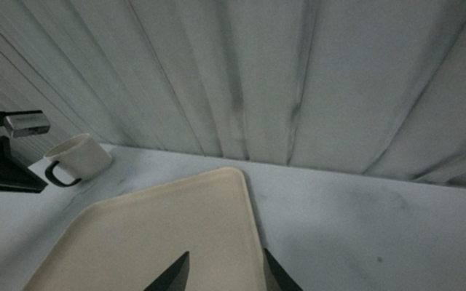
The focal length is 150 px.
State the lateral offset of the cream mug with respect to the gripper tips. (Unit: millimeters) 355 to the left
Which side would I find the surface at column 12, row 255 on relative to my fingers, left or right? left
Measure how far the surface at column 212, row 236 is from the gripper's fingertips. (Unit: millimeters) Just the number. 130
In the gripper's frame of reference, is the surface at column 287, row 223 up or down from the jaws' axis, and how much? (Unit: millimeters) 41 down
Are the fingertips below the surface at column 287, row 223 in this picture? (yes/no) Yes
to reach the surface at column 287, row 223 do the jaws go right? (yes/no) Yes
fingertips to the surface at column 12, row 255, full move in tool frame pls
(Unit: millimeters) 362 to the left, 133 down, 170 forward
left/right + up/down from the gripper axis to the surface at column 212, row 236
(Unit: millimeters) 22 to the left, 61 down
